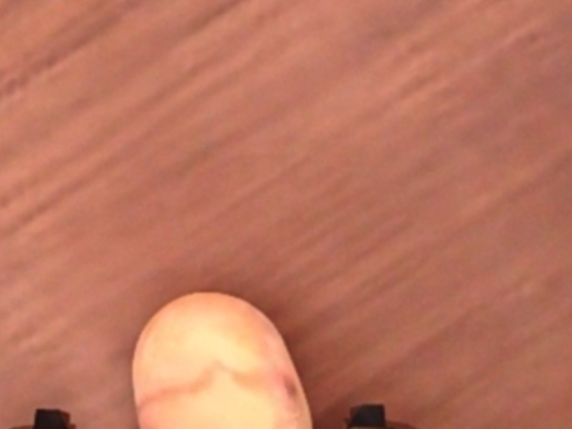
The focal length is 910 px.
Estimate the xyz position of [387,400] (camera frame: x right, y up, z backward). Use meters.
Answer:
(0.020, -0.037, -0.183)

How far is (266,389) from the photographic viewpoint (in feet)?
0.534

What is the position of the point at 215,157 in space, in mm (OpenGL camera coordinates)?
(-14, 11, -172)

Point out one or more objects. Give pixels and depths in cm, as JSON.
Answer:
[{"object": "light yellow food", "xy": [220, 366], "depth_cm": 16.0}]

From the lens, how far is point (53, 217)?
0.171m

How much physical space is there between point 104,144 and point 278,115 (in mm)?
33

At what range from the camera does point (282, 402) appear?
0.164m

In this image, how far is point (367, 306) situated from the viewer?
0.180 metres

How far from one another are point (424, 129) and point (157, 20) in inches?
2.14

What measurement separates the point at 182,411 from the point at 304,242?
0.040 metres

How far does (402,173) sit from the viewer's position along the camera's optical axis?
0.177 m

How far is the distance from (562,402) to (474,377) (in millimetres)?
19

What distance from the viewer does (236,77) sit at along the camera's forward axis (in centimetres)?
17.1

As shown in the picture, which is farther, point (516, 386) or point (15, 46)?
point (516, 386)

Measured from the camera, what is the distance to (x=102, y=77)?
0.168 metres

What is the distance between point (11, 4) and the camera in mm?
164
